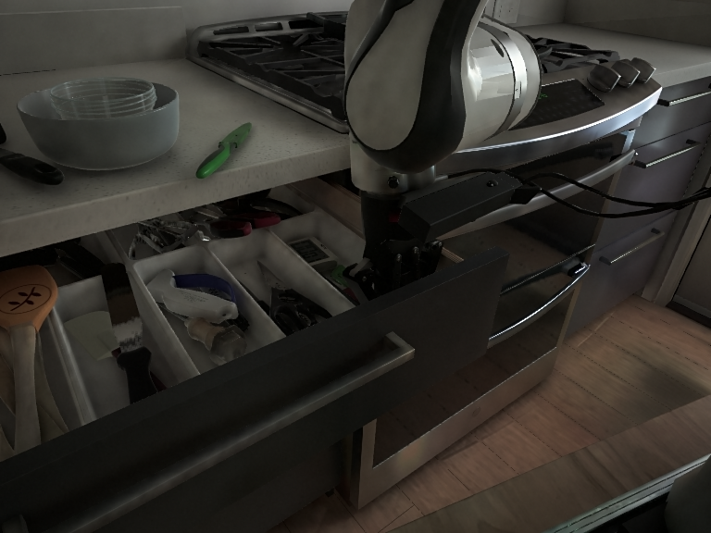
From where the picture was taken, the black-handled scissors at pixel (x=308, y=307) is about 62.5 cm away.
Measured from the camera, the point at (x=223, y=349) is 53.2 cm away.
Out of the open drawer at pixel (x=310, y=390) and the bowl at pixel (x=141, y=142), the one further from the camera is the bowl.
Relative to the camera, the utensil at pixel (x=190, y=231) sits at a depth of 68.5 cm.
